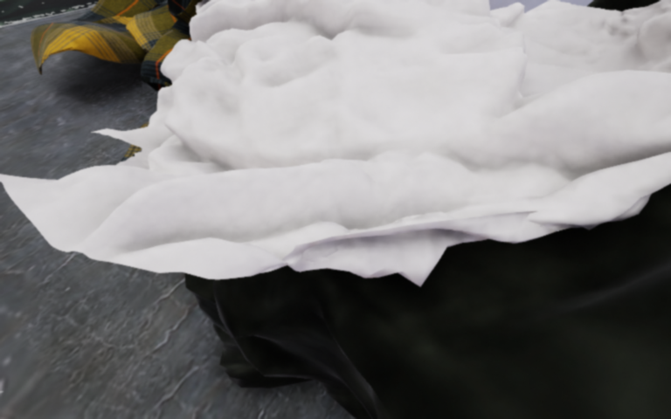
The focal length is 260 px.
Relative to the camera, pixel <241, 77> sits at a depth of 5.3 in.
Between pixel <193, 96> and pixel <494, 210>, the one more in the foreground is pixel <494, 210>.
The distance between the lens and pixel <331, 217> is 2.3 in.
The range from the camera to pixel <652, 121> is 2.4 in.
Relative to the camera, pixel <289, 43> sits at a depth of 5.5 in.
